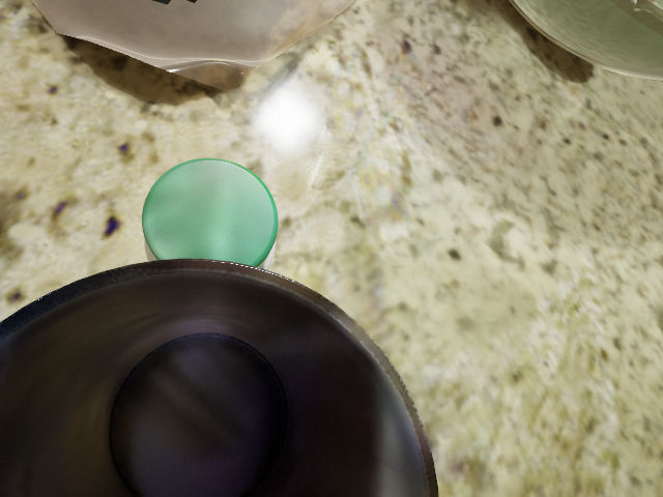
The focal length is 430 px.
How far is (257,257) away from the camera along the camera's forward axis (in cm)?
13.4

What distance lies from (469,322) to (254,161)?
5.96 inches

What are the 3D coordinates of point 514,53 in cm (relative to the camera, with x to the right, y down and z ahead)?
(13.1, -14.0, 30.8)

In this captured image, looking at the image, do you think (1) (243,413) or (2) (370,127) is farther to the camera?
(2) (370,127)

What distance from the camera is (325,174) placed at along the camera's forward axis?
245 millimetres

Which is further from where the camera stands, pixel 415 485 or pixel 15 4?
pixel 15 4

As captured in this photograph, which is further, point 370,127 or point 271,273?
point 370,127

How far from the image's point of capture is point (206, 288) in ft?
0.296

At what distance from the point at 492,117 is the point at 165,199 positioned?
23.5 cm

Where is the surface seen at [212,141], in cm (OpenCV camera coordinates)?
(-6.4, -5.8, 23.2)

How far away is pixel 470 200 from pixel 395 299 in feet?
0.272

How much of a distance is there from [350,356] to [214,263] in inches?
1.37

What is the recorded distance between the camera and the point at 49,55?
0.722 feet

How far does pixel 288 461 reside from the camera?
179 mm

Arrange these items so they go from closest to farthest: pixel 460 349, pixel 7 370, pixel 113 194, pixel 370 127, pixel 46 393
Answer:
1. pixel 7 370
2. pixel 46 393
3. pixel 113 194
4. pixel 460 349
5. pixel 370 127

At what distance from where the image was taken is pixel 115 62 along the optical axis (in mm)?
228

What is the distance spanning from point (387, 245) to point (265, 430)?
115mm

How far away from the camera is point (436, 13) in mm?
298

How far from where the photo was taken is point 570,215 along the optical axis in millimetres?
284

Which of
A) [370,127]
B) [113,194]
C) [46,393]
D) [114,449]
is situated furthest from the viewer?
[370,127]

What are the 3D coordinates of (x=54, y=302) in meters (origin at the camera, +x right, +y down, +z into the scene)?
(-0.044, 0.009, 0.068)

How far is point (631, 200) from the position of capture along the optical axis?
0.991 feet

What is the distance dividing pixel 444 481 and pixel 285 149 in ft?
0.640
